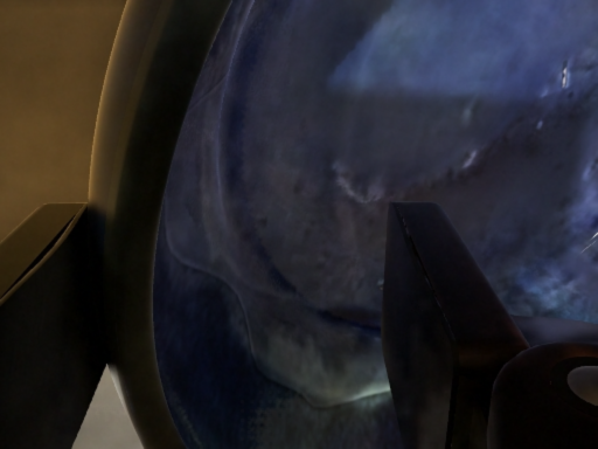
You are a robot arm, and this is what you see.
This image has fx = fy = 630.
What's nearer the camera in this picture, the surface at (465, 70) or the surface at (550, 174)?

That's the surface at (465, 70).

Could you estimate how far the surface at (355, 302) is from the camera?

16.3 centimetres or so.

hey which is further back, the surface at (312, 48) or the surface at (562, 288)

That would be the surface at (562, 288).

